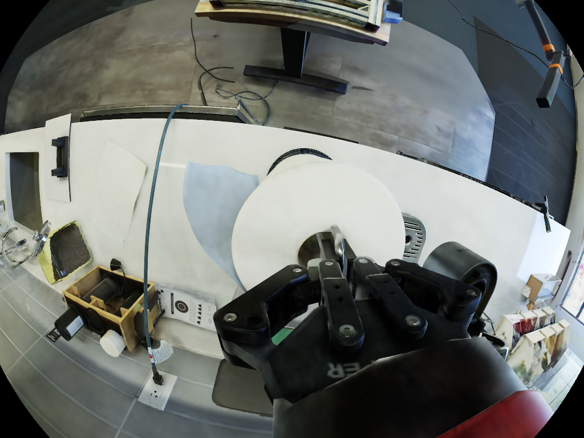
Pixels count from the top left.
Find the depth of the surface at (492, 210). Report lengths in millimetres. About 527 millimeters
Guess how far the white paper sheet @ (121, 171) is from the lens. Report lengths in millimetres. About 484 millimeters
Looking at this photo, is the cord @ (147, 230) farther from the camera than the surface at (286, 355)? Yes
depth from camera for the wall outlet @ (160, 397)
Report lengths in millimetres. About 345 millimeters
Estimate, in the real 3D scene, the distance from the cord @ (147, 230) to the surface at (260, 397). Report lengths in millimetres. About 409 millimeters
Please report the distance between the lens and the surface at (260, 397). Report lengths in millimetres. About 326 millimeters
